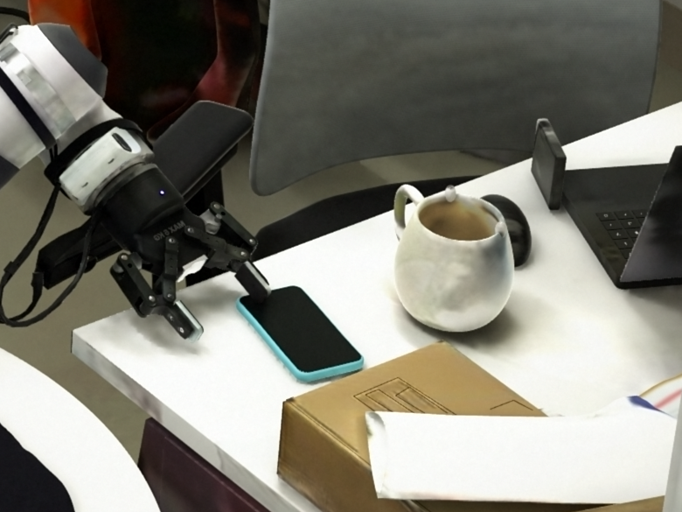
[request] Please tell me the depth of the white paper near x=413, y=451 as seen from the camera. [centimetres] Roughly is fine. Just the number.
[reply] 269
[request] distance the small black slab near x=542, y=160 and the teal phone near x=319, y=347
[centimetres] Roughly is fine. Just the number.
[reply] 40
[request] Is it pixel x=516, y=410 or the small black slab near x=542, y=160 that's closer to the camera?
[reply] pixel x=516, y=410
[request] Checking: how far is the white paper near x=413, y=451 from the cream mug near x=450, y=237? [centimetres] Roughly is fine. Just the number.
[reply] 45
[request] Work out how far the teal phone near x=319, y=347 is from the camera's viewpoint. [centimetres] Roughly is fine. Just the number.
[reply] 299
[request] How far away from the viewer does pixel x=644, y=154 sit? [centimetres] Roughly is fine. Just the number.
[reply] 337
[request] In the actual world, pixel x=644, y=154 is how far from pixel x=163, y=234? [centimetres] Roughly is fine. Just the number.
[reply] 60
